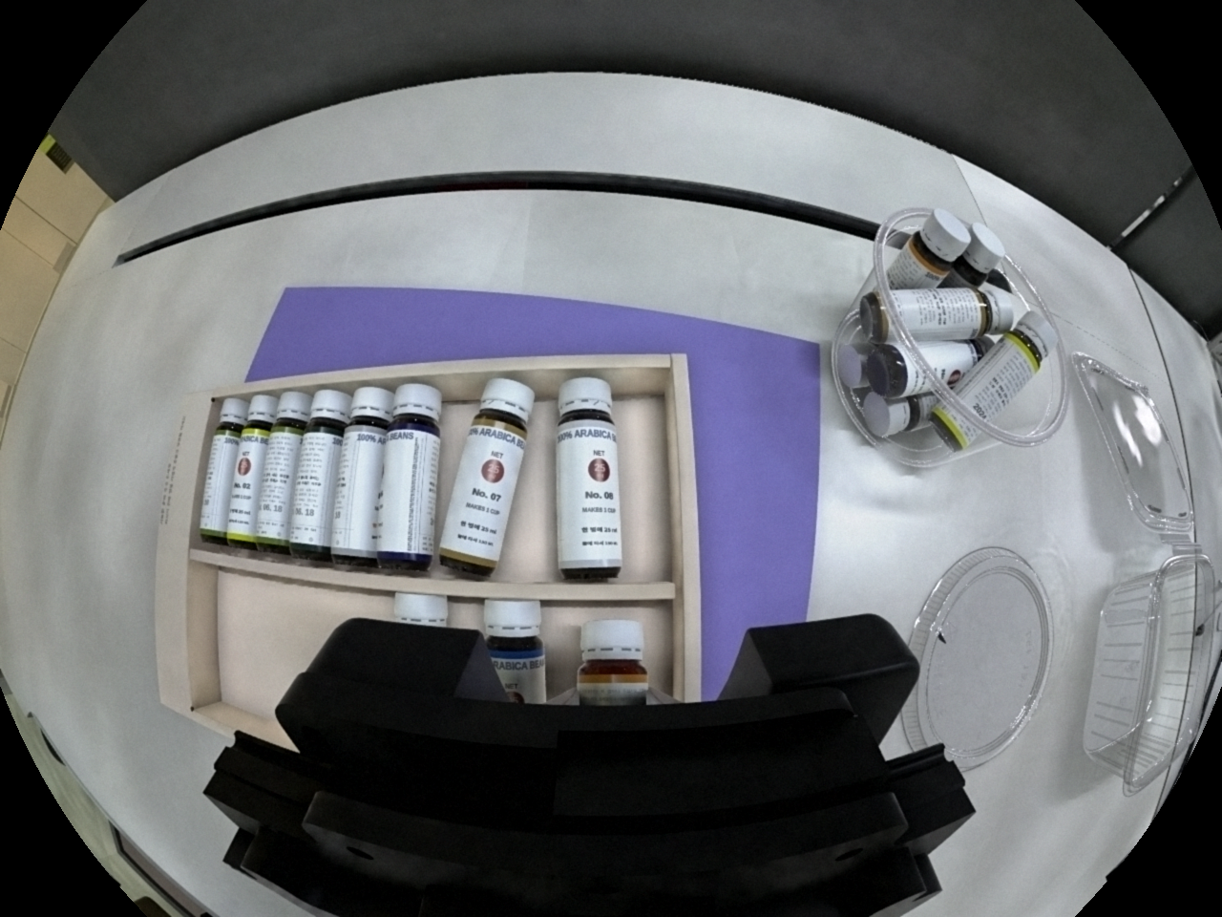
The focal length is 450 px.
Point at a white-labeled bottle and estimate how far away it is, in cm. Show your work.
Position in the image: (484, 502)
Endpoints: (464, 571), (502, 410)
Span in the image = √((502 - 464)² + (571 - 410)²) = 165 px
Real span ≈ 6.4 cm
Depth = focal length × real span / span in the image = 450 × 6.4 / 165 = 17.5 cm
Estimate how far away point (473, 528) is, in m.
0.160
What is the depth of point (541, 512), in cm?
18.5
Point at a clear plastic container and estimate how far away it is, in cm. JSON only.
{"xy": [1114, 400], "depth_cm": 18.5}
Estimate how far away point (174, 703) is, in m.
0.133
